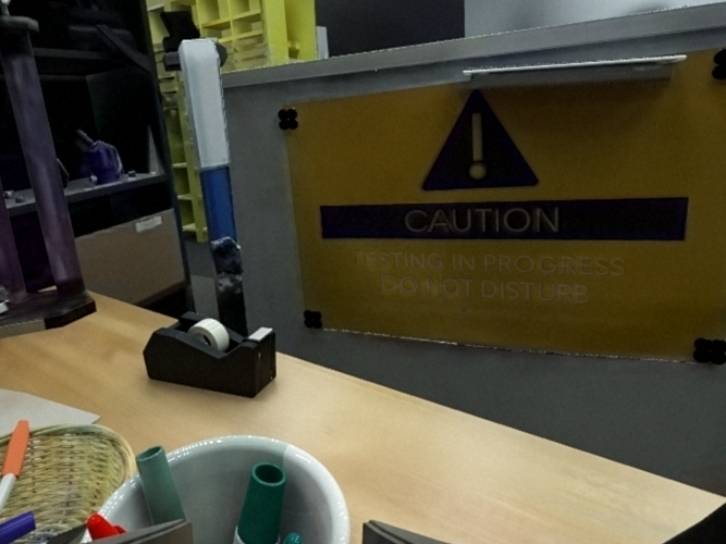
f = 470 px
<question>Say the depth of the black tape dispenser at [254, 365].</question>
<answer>Roughly 45.5 cm from the viewpoint.</answer>
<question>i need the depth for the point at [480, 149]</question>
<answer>Maybe 104.0 cm.</answer>
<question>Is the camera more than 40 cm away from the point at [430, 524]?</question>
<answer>nope</answer>
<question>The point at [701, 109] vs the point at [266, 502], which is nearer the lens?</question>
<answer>That's the point at [266, 502].</answer>
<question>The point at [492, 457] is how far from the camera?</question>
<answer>It's about 39.6 cm away.</answer>
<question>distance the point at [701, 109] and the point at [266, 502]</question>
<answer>Around 104.4 cm.</answer>
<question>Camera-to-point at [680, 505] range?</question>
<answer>The point at [680, 505] sits about 35.5 cm away.</answer>
